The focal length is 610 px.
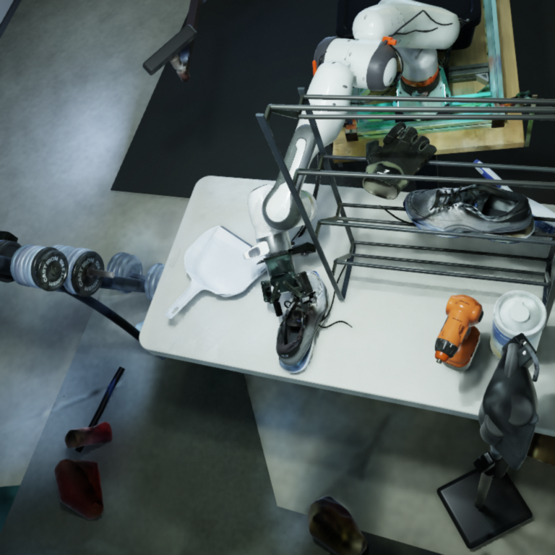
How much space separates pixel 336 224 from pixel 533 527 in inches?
55.67

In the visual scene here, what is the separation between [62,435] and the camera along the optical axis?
8.909 ft

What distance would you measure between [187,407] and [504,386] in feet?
5.526

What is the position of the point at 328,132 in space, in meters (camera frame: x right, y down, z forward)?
(0.123, -0.349, 1.478)

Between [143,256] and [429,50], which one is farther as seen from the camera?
[143,256]

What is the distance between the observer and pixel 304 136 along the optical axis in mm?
1456

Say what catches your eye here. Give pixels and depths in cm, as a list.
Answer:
- black glove [392,157]: 130.4 cm
- black wire rack [551,290]: 133.6 cm
- white dustpan [222,257]: 186.9 cm

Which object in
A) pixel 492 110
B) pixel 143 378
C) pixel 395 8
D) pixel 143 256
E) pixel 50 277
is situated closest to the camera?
pixel 492 110

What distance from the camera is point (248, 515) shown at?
2351 mm

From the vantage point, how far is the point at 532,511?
6.947 ft

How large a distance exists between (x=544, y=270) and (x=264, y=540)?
4.693ft

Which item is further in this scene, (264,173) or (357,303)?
(264,173)

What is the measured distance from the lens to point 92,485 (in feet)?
8.138

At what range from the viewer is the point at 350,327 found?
5.464 ft

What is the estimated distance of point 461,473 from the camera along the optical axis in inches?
87.76

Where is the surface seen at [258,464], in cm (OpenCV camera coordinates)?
(-7.6, 73.9, 242.8)

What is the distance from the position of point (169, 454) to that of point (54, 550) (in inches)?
23.37

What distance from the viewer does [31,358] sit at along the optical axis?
116.36 inches
